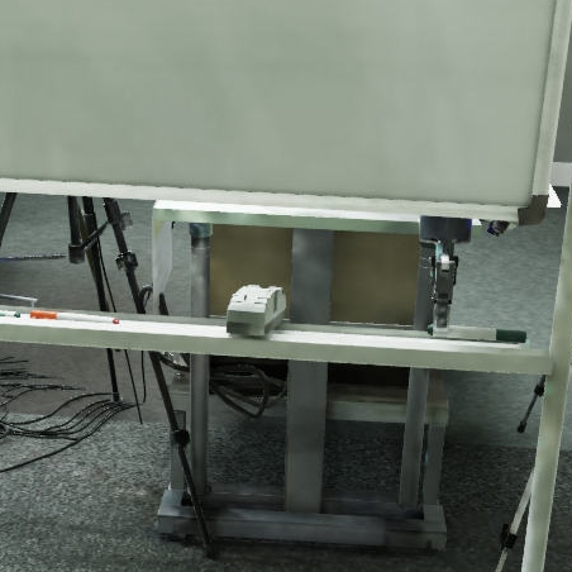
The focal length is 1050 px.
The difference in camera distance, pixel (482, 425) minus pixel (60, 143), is one hundred twenty-six centimetres.
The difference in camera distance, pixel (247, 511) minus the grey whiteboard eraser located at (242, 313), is seventy-three centimetres.
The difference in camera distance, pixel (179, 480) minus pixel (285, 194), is eighty-four centimetres.
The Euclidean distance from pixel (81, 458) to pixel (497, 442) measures one hundred two centimetres.
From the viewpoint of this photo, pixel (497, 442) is two hundred sixty-one centimetres away.
